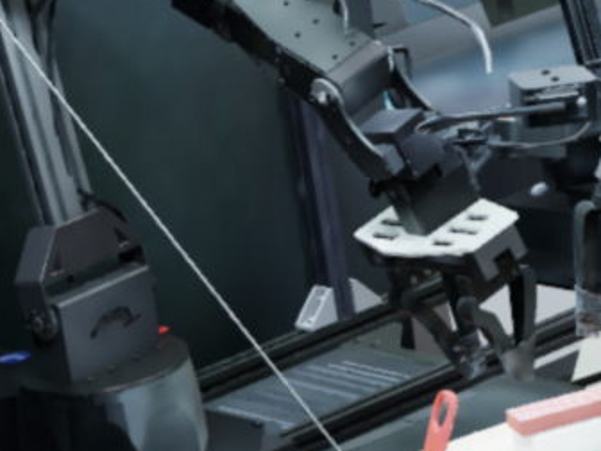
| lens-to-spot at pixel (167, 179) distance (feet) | 10 |
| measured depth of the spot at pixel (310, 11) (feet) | 9 |
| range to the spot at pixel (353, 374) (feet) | 10 |
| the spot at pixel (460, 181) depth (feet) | 9 |
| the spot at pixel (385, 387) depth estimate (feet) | 10 |
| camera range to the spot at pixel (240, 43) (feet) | 9 |
